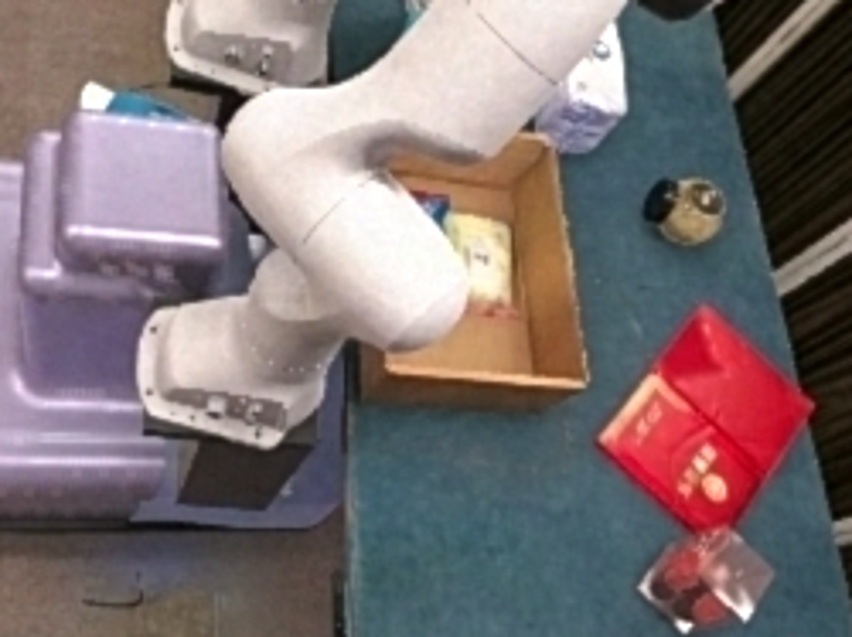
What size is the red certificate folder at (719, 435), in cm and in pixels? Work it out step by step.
Actual size ≈ 22.3 cm
Edges: (644, 376), (769, 474)
Apparent size = sqrt((769 - 644)^2 + (474 - 376)^2) = 159 px
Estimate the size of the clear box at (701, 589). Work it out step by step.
Actual size ≈ 13.2 cm
Edges: (671, 619), (746, 545)
Apparent size = sqrt((746 - 671)^2 + (619 - 545)^2) = 105 px
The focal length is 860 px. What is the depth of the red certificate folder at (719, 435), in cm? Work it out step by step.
Distance from the camera = focal length * actual size / apparent size = 860 * 22.3 / 159 = 120.6 cm
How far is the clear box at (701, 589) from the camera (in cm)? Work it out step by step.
Distance from the camera = focal length * actual size / apparent size = 860 * 13.2 / 105 = 108.1 cm
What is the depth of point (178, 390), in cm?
94.7
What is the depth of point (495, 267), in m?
1.168
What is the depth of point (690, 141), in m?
1.393
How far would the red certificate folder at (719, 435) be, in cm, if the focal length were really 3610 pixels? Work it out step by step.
Distance from the camera = focal length * actual size / apparent size = 3610 * 22.3 / 159 = 506.3 cm
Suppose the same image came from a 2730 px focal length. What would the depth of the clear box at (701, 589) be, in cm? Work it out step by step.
Distance from the camera = focal length * actual size / apparent size = 2730 * 13.2 / 105 = 343.2 cm
